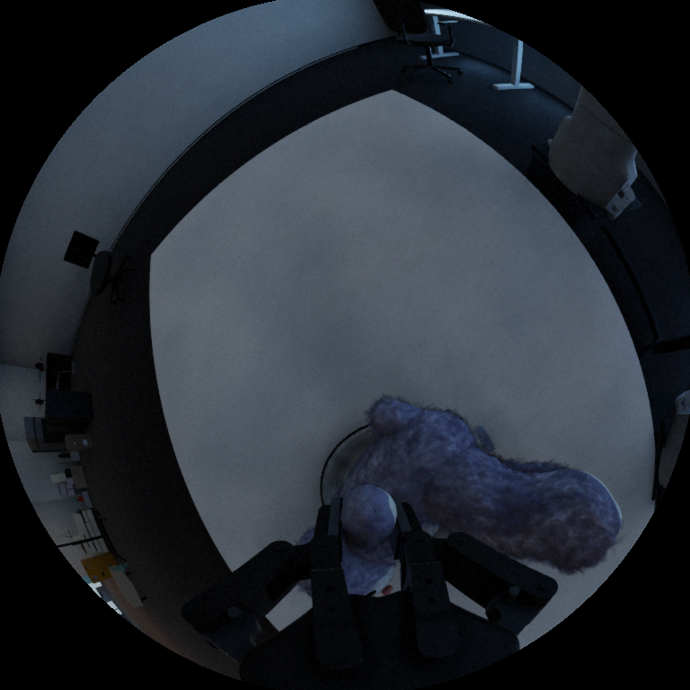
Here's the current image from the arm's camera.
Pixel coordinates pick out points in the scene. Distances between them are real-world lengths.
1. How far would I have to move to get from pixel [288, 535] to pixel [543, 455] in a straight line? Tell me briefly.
0.367 meters
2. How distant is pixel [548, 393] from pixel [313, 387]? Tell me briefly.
0.294 meters
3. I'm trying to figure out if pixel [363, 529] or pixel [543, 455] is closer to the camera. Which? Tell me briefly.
pixel [363, 529]
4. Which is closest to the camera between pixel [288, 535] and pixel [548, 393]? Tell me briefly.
Pixel [548, 393] sits closer.
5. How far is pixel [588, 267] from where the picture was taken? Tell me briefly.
Estimated at 0.203 meters.
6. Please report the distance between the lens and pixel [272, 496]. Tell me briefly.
Estimated at 0.297 meters.
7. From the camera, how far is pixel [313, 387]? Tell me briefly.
Approximately 0.301 meters.
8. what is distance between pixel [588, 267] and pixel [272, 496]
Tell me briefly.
About 0.562 meters apart.
